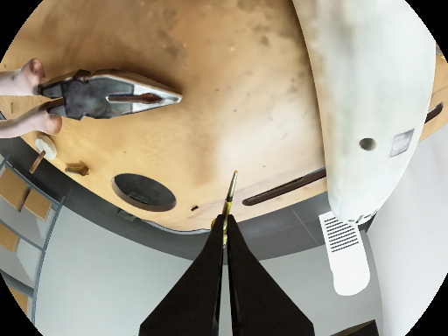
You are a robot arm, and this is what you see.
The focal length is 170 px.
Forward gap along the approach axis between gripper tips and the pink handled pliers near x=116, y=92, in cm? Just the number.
1.4

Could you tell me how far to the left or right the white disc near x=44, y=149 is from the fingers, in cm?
left 19.2

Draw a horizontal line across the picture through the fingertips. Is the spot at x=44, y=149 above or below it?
above

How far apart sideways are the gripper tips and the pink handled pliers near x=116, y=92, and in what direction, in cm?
left 5.7

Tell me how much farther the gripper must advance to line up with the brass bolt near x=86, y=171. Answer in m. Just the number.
0.048

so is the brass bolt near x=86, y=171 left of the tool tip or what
yes

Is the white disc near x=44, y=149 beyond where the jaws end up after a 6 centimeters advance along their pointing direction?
no

